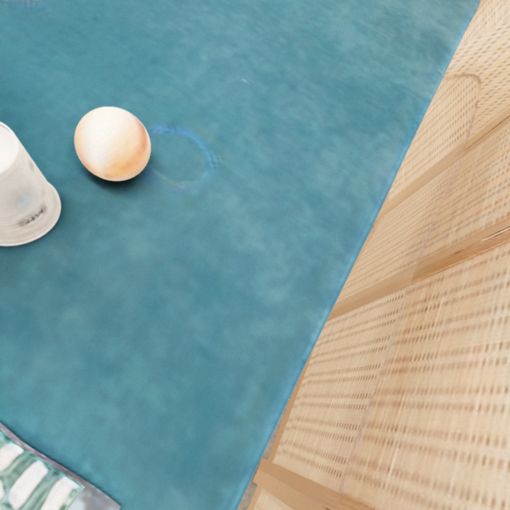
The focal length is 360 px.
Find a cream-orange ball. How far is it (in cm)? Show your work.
Pixel: (102, 135)
Endpoints: (96, 175), (128, 112)
Apparent size = √((128 - 96)² + (175 - 112)²) = 71 px
Physical size ≈ 6.2 cm
Distance from the camera = focal length · physical size / apparent size = 360 · 6.2 / 71 = 31.4 cm
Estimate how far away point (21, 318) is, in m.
0.283
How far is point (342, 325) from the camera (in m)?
0.930
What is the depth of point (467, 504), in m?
0.384
